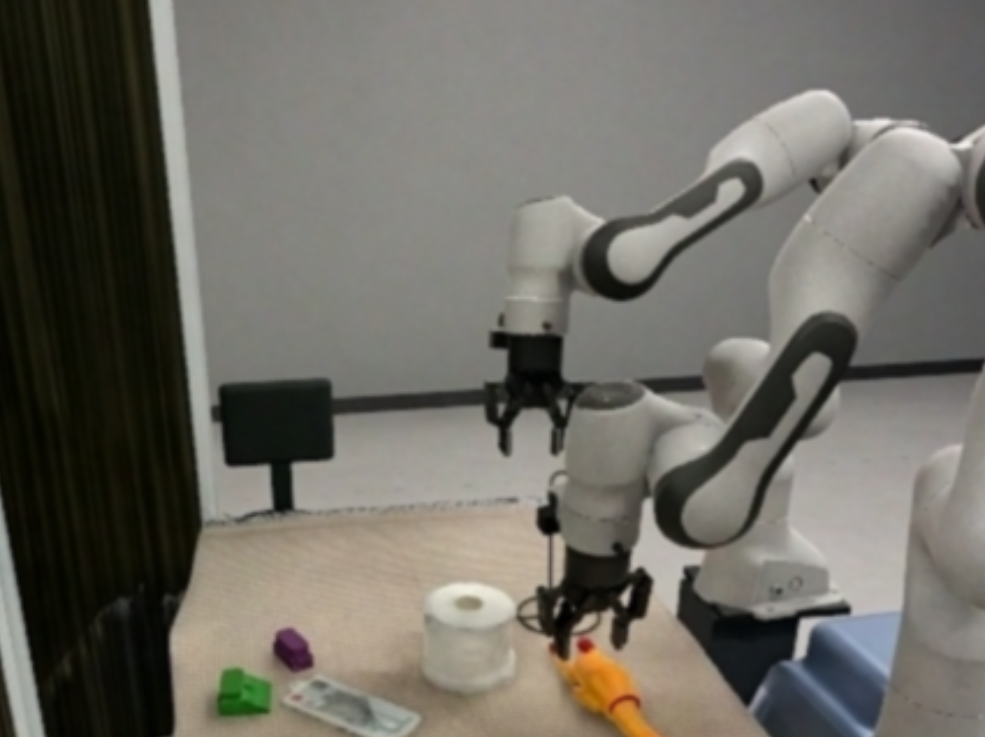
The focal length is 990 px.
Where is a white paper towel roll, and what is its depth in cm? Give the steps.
Location: (464, 629)
Opposite edges: (469, 581), (469, 692)
Apparent span = 692 - 581 = 111 px
Real span: about 15.8 cm
Depth = focal length * real span / apparent span = 990 * 15.8 / 111 = 140.9 cm
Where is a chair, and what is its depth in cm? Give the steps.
Location: (265, 418)
Opposite edges: (222, 451), (333, 444)
Apparent span = sqrt((333 - 222)^2 + (451 - 444)^2) = 111 px
Real span: about 25.8 cm
Depth = focal length * real span / apparent span = 990 * 25.8 / 111 = 230.1 cm
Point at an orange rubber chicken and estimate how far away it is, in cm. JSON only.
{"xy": [613, 698], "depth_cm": 124.2}
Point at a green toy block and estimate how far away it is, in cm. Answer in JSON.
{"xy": [249, 701], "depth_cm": 126.8}
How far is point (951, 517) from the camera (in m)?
0.929
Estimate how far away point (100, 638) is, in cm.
213.2
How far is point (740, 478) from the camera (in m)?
0.938
